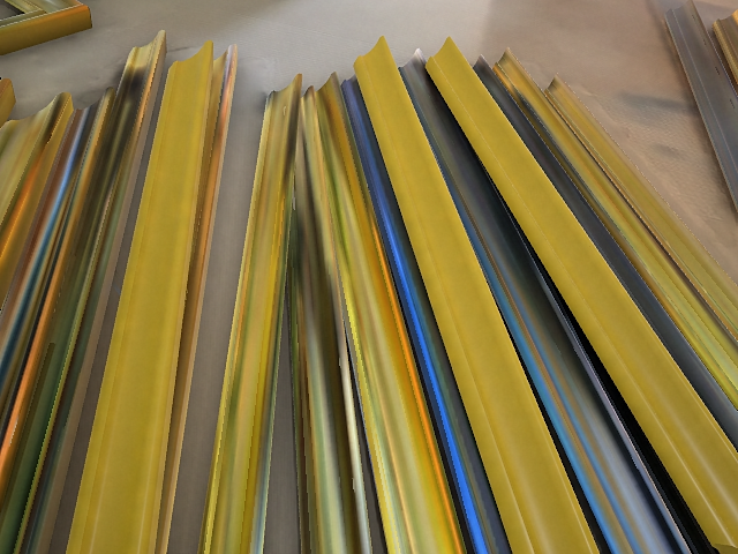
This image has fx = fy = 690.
- between the spot at (352, 470) and the long grey molding @ (706, 82) which is further from camera
a) the spot at (352, 470)
b) the long grey molding @ (706, 82)
- b
- Distance of the spot at (717, 502) from camera < 0.4 metres?
a) No
b) Yes
- b
- Along the viewing direction, how far away is the spot at (641, 88)?
a) 0.456 metres
b) 0.832 metres
- a
- What's the length of the vector from the spot at (474, 57) to the long grey molding @ (706, 82)?
a) 0.409 metres
b) 0.156 metres
c) 0.252 metres
d) 0.096 metres
- b
- I'd like the distance from the camera to the spot at (247, 551).
a) 0.188 metres
b) 0.304 metres
c) 0.116 metres
d) 0.072 metres
- a
- Depth estimate for the spot at (159, 60), please.
a) 0.371 metres
b) 0.565 metres
- a
- Next, the distance between the spot at (717, 502) and the spot at (247, 551).
a) 0.142 metres
b) 0.405 metres
c) 0.239 metres
d) 0.685 metres
- a
